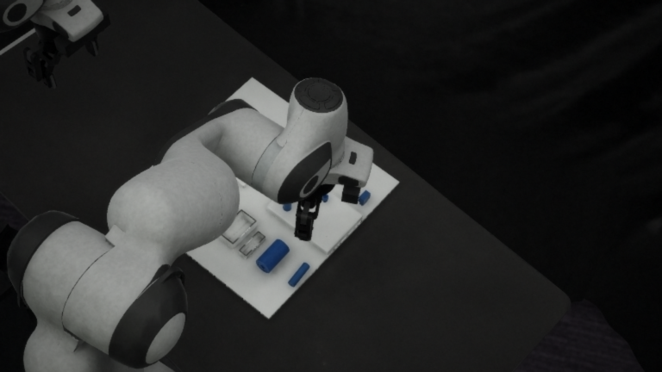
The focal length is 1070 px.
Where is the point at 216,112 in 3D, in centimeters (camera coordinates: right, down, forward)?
(-15.9, -10.3, 149.5)

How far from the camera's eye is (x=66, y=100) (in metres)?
2.16

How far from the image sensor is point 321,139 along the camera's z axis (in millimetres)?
1494

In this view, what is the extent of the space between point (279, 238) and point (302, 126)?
0.57m

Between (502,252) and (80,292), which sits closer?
(80,292)

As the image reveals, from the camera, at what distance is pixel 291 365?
6.183 ft

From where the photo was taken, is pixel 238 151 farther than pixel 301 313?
No

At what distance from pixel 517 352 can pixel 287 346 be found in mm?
411

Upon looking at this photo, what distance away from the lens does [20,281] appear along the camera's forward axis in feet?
3.90

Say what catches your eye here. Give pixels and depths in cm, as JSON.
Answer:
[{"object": "thick blue cylinder", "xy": [277, 247], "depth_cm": 196.2}]

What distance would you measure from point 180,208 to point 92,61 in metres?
1.10

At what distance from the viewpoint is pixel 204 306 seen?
193.7 centimetres

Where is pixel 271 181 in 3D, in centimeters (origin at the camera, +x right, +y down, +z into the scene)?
(-8.2, -0.7, 147.6)

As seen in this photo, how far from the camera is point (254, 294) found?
6.385 feet

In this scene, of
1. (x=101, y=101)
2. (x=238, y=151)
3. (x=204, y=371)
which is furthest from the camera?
(x=101, y=101)

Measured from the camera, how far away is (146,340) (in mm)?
1145

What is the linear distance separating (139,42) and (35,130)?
29.2 cm

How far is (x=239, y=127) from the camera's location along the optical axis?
4.895 ft
